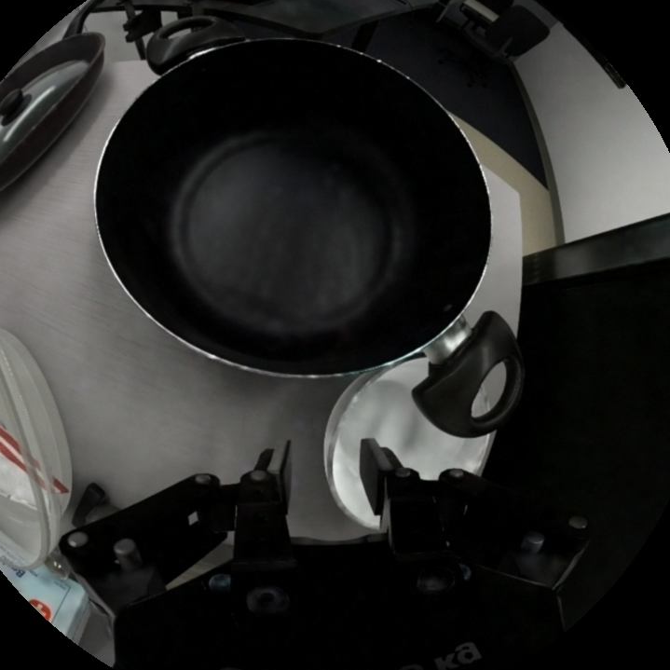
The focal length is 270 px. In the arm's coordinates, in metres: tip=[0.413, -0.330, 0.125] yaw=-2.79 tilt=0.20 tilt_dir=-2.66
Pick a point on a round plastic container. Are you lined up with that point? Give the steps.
Round plastic container: at (41, 409)
Spot straight below the gripper: (298, 412)
Error right in the image: about -0.224 m
Error up in the image: about -0.004 m
Image right, in the arm's axes = (cos(yaw), sin(yaw)) = (cos(-2.79), sin(-2.79)) = (-0.939, -0.344)
Image up, in the arm's axes = (-sin(yaw), cos(yaw)) = (0.344, -0.939)
Move = error right * image right + error up * image up = -0.224 * (-0.939, -0.344) + (-0.004) * (0.344, -0.939) = (0.209, 0.081) m
Goal = tip + move = (0.413, -0.330) + (0.209, 0.081) = (0.622, -0.249) m
Distance to move = sqrt(0.209^2 + 0.081^2) = 0.224 m
Lined up (within 0.02 m)? 0.224 >= 0.02, so no
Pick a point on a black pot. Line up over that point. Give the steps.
Black pot: at (292, 246)
Spot straight below the gripper: (298, 412)
Error right in the image: about -0.006 m
Error up in the image: about 0.137 m
Image right, in the arm's axes = (cos(yaw), sin(yaw)) = (cos(-2.79), sin(-2.79)) = (-0.939, -0.344)
Image up, in the arm's axes = (-sin(yaw), cos(yaw)) = (0.344, -0.939)
Move = error right * image right + error up * image up = -0.006 * (-0.939, -0.344) + 0.137 * (0.344, -0.939) = (0.053, -0.127) m
Goal = tip + move = (0.413, -0.330) + (0.053, -0.127) = (0.466, -0.457) m
Distance to move = sqrt(0.053^2 + (-0.127)^2) = 0.138 m
Lined up already (within 0.02 m)? 0.138 >= 0.02, so no
